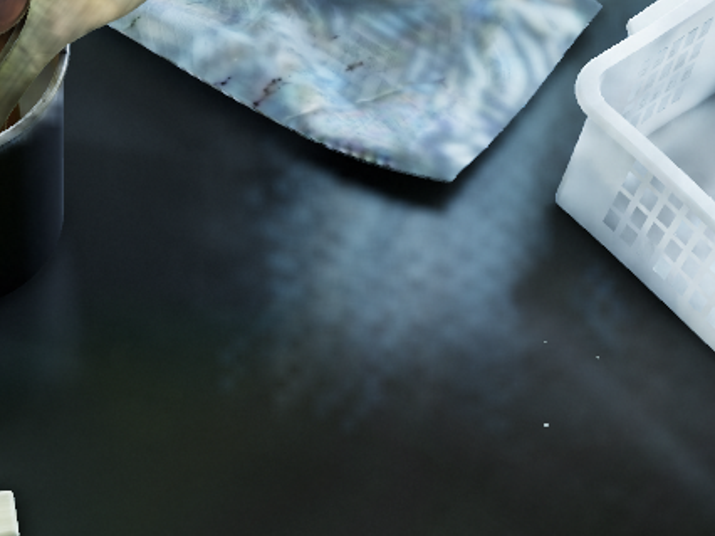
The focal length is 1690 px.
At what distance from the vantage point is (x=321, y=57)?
1.065m

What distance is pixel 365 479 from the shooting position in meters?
0.929

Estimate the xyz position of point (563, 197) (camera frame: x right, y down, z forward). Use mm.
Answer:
(126, -43, 1029)

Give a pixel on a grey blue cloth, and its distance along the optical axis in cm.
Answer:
(432, 10), 108.9 cm

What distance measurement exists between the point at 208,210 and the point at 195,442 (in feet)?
0.492

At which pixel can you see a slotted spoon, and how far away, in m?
(52, 7), 0.829 m

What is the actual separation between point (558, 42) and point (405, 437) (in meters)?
0.300

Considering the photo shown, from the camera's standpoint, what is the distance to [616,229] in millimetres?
1006

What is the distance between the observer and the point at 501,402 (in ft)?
3.163

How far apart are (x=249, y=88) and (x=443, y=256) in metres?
0.158

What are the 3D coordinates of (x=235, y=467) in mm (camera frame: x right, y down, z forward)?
(-66, 108, 923)

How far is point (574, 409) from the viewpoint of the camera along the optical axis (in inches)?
38.12

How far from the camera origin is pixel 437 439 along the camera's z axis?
94.7 cm

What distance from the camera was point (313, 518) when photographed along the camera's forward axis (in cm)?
91.3

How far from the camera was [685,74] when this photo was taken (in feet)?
3.434
